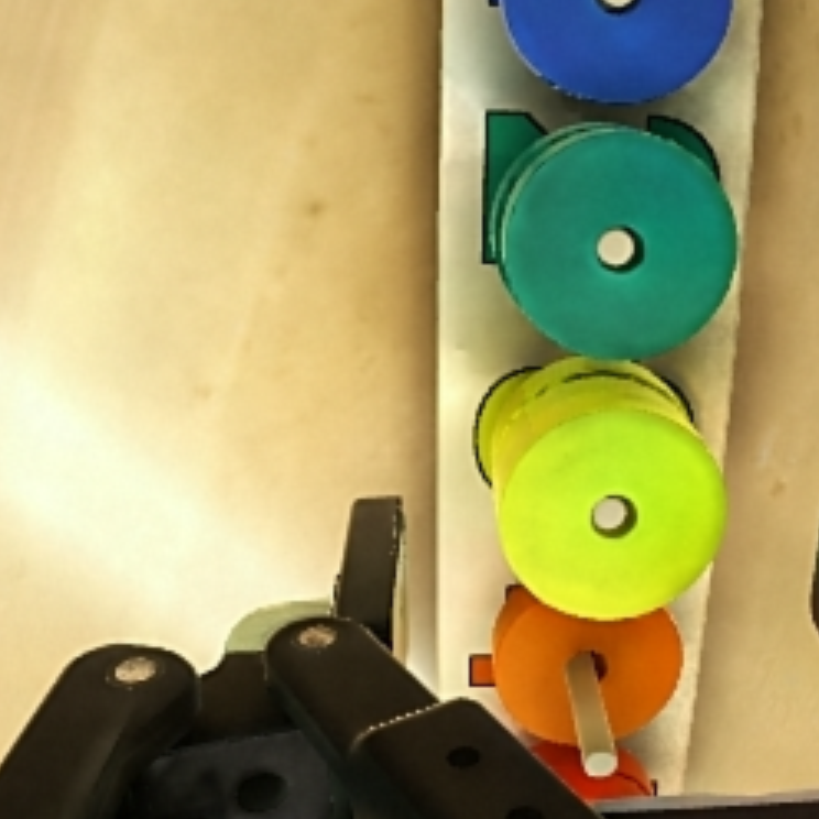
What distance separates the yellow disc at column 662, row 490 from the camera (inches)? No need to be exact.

about 7 in

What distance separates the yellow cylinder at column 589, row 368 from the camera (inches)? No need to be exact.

about 7 in

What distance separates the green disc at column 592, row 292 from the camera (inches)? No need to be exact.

about 7 in

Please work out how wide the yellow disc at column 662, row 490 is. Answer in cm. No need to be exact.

about 4 cm

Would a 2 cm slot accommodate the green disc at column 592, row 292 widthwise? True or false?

false

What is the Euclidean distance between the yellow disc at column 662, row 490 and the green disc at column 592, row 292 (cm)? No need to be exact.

about 3 cm

